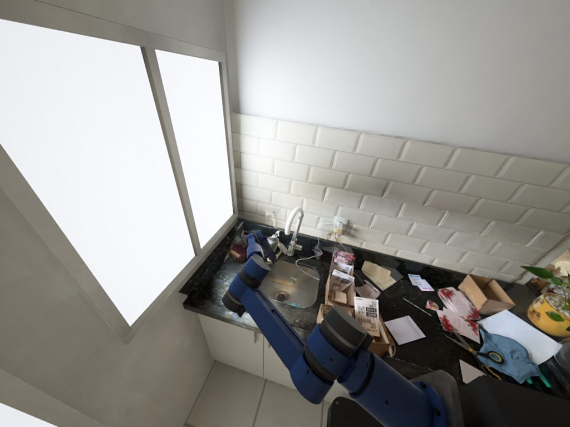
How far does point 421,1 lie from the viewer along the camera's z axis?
697 millimetres

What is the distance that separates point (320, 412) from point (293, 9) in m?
2.23

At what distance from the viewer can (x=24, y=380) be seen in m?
0.45

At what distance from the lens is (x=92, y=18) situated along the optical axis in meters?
0.42

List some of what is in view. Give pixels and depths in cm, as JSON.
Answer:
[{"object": "small open cardboard box", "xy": [472, 290], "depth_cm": 107.3}, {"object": "large white sheet", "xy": [536, 342], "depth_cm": 84.1}, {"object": "blue cloth", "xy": [519, 369], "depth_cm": 80.5}]

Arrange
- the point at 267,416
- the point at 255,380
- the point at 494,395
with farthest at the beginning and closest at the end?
the point at 255,380 > the point at 267,416 > the point at 494,395

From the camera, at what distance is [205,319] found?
1131mm

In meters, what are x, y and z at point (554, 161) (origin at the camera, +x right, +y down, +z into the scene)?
(1.126, -0.217, 0.826)

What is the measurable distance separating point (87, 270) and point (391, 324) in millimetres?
1179

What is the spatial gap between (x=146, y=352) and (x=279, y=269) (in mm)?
764

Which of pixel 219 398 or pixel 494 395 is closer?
pixel 494 395

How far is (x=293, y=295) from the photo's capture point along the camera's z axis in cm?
125.5

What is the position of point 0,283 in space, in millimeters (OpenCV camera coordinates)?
(-556, 138, 387)

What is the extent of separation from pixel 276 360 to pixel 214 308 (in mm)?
534

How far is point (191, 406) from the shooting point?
1.30 meters

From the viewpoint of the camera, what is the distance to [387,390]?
1.190 ft

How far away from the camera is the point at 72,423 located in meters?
0.55

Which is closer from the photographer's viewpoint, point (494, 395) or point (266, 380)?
point (494, 395)
